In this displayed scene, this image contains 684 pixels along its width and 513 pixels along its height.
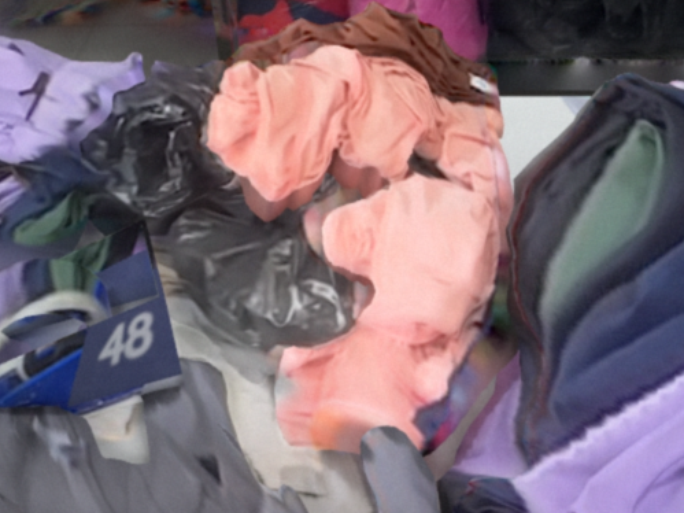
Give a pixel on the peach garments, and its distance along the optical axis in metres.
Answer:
[410,139], 0.667 metres

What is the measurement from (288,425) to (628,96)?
0.351 meters

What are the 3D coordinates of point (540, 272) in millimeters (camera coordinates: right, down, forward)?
(142, 11, 609)

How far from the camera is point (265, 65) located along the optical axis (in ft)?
2.455

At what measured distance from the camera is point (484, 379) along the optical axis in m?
0.606

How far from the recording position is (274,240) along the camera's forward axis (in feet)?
2.207

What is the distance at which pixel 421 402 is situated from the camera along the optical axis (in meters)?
0.585

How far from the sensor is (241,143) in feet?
2.141

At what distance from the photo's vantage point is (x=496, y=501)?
0.494m

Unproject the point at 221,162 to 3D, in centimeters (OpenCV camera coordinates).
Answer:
(-9.8, -7.6, 67.2)

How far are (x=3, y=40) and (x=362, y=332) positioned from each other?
598mm

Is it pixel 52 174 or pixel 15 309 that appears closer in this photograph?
pixel 15 309

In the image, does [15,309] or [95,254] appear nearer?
[15,309]

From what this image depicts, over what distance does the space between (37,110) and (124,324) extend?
34.0 centimetres

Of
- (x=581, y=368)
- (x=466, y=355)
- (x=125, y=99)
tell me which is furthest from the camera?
(x=125, y=99)

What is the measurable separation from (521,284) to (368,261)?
0.112m

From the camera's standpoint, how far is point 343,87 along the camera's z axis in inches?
26.52

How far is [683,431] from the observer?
51.1 cm
